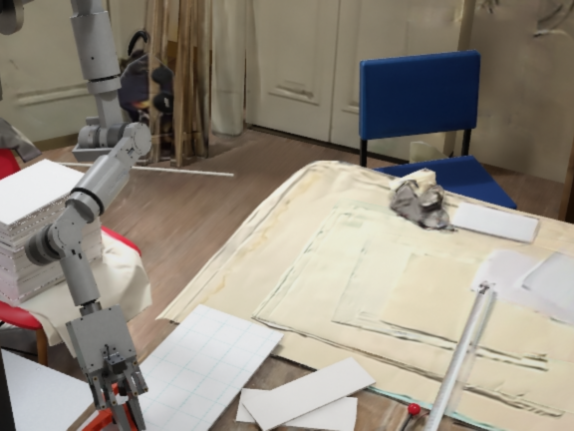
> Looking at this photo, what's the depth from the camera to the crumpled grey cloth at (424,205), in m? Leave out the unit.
2.22
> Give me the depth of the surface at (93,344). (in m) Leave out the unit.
1.55
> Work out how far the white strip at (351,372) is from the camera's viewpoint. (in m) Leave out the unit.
1.75
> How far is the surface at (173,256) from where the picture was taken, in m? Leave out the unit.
3.24
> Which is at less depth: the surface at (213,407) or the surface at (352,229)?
surface at (213,407)
